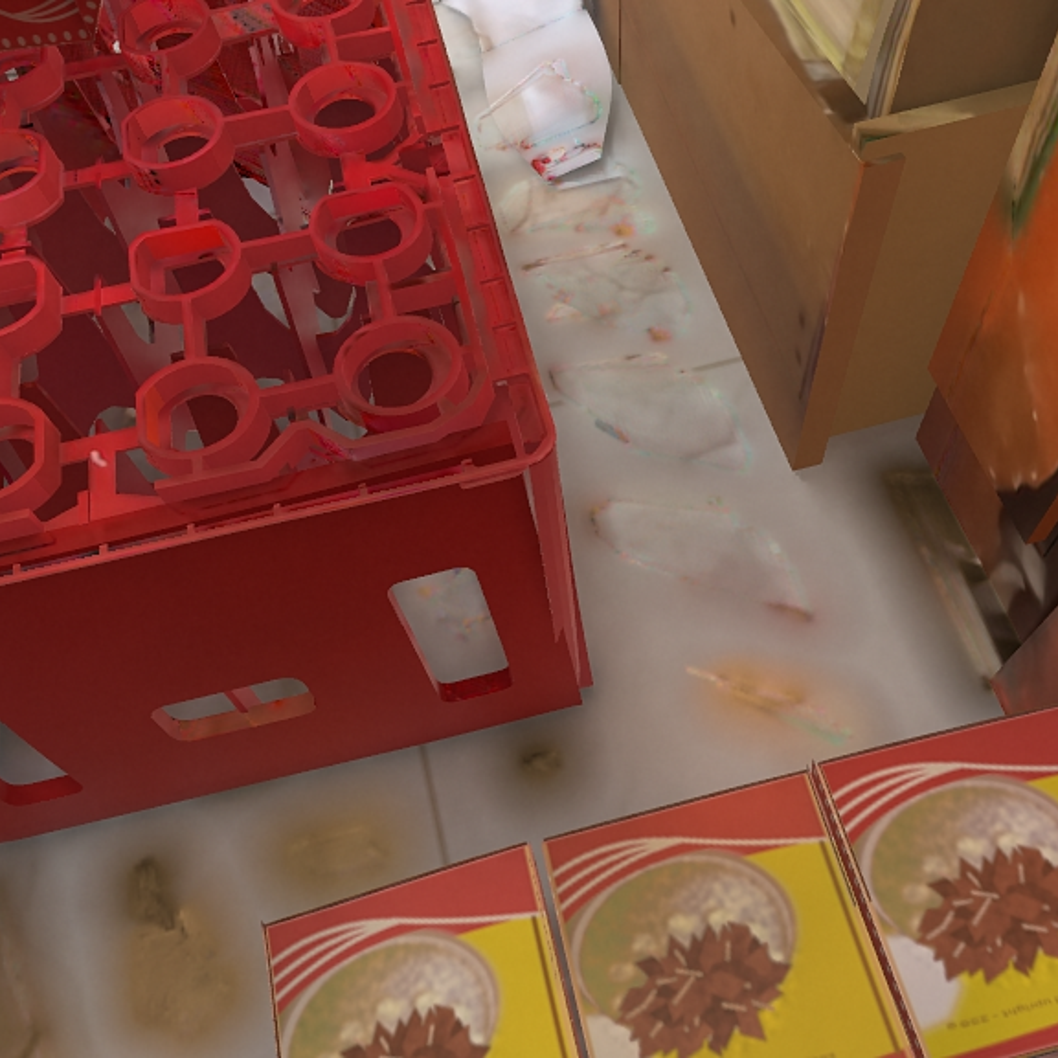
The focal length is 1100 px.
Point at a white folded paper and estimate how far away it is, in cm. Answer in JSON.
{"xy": [551, 87], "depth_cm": 72.6}
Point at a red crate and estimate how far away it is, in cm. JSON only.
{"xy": [248, 539], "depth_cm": 35.7}
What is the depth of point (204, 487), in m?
0.345
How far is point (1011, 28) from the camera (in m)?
0.385
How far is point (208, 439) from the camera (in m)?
0.428
